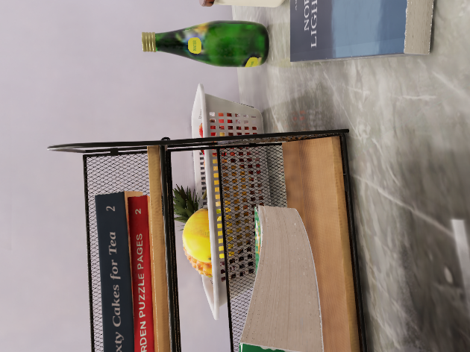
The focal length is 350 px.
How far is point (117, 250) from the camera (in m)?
0.266
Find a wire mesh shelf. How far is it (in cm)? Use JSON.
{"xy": [304, 180], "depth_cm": 38.1}
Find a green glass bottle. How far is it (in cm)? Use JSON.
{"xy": [224, 48], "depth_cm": 50.5}
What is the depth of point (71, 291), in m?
0.642
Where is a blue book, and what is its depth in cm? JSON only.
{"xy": [348, 9], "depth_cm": 26.5}
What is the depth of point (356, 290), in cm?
31.5
